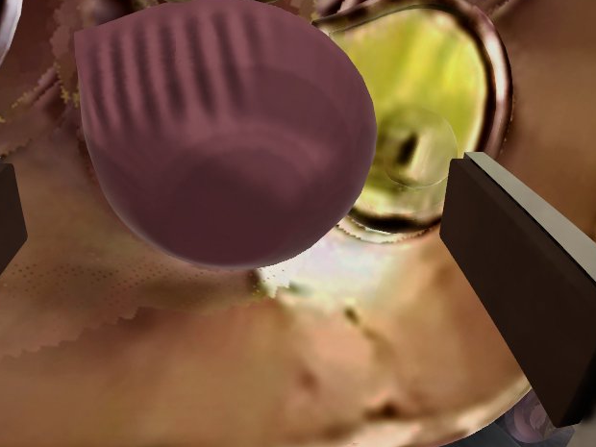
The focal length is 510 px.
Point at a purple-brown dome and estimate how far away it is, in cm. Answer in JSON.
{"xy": [237, 107], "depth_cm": 9.1}
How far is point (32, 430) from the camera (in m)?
0.084
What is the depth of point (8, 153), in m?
0.122
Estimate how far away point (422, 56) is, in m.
0.128
